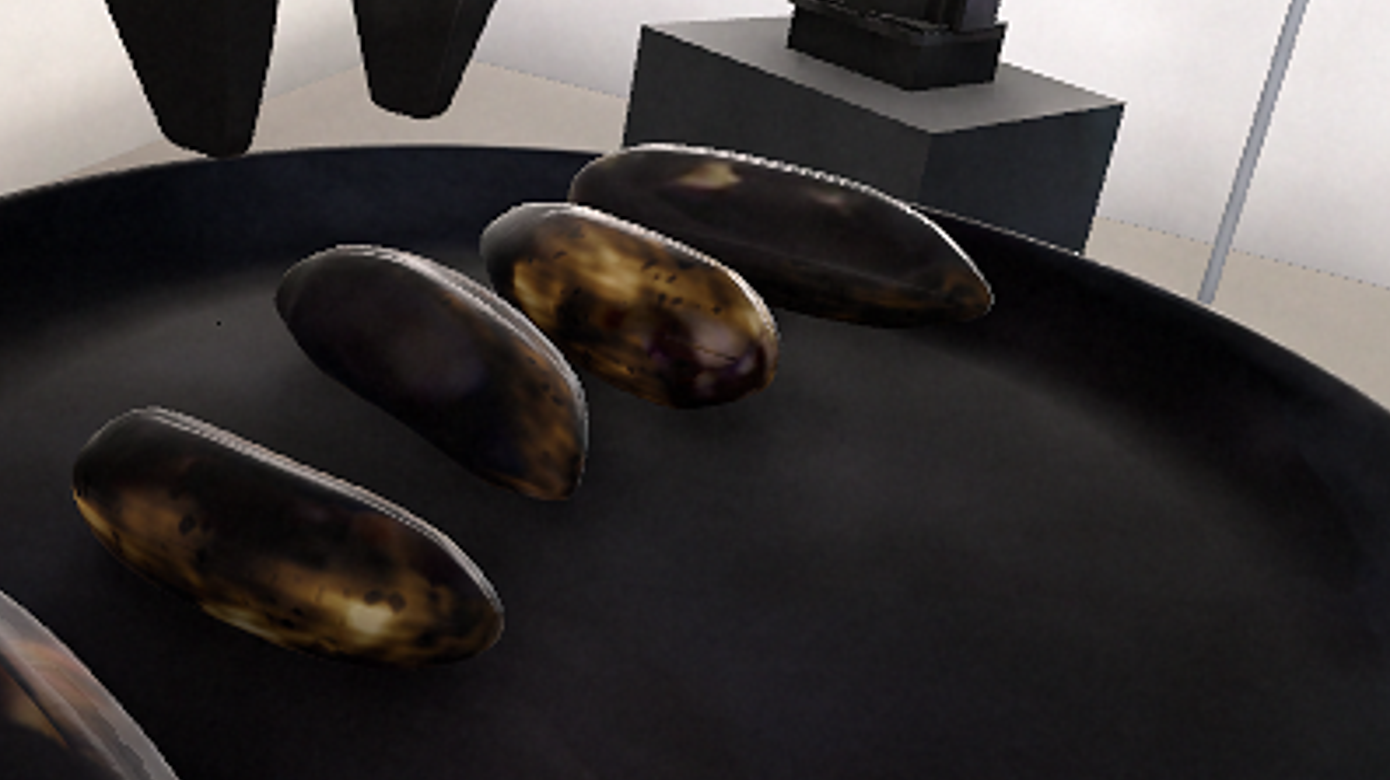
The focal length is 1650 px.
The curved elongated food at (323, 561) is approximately 0.023 m in width.
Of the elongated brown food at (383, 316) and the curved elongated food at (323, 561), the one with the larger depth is the elongated brown food.
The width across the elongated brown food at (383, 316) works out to 0.027 m.
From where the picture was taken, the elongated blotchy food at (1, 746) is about 0.170 m away.
